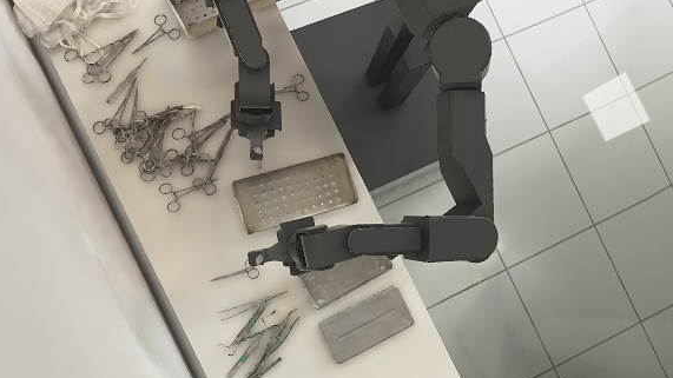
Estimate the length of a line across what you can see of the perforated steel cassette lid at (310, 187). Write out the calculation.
Physical size ≈ 26.7 cm
Opposite edges: (238, 209), (351, 175)
Size in pixels = √((351 - 238)² + (209 - 175)²) = 118 px
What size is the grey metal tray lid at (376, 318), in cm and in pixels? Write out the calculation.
Physical size ≈ 20.0 cm
Opposite edges: (327, 344), (406, 303)
Size in pixels = √((406 - 327)² + (344 - 303)²) = 89 px
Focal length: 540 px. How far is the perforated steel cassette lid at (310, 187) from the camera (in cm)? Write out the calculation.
Depth = focal length · physical size / size in pixels = 540 · 26.7 / 118 = 122.2 cm
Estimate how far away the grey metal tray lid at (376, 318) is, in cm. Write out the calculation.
Depth = focal length · physical size / size in pixels = 540 · 20.0 / 89 = 121.3 cm
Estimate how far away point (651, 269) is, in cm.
229.4
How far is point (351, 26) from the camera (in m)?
1.864
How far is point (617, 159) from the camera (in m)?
2.325
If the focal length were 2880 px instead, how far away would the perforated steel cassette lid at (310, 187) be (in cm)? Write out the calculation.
Depth = focal length · physical size / size in pixels = 2880 · 26.7 / 118 = 651.7 cm
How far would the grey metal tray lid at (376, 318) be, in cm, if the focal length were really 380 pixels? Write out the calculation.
Depth = focal length · physical size / size in pixels = 380 · 20.0 / 89 = 85.4 cm
